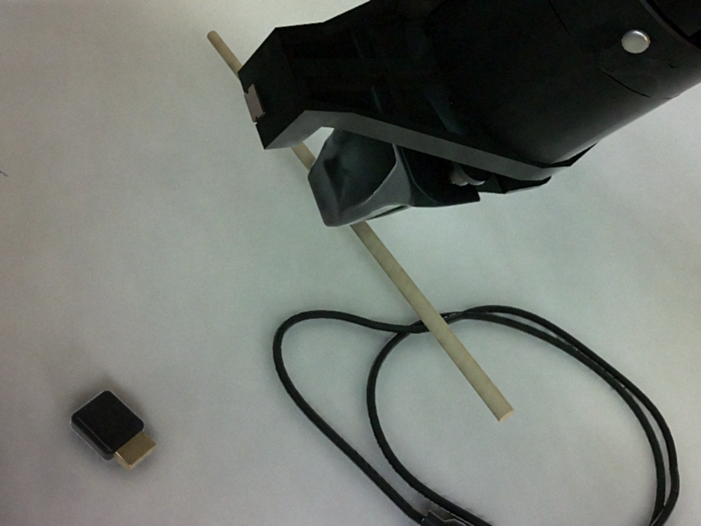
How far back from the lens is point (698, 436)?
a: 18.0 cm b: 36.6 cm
b
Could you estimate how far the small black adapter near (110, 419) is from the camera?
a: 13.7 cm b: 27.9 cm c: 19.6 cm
b
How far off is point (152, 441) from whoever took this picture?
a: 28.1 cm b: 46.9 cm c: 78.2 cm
a
